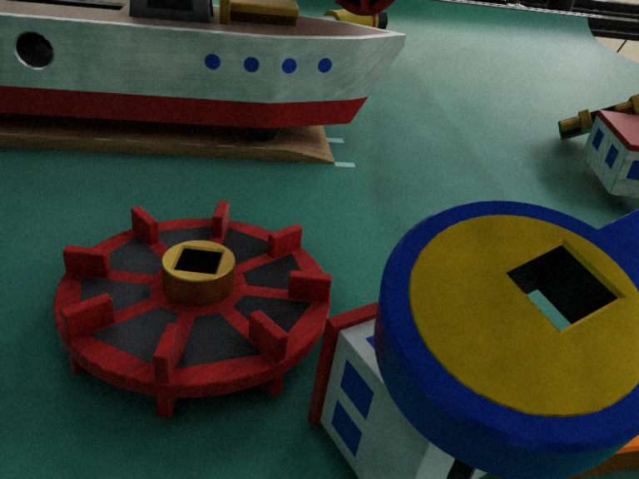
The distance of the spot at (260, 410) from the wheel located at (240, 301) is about 2.7cm.
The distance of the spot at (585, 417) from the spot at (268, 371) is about 7.2cm.
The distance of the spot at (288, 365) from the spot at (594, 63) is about 47.9cm.
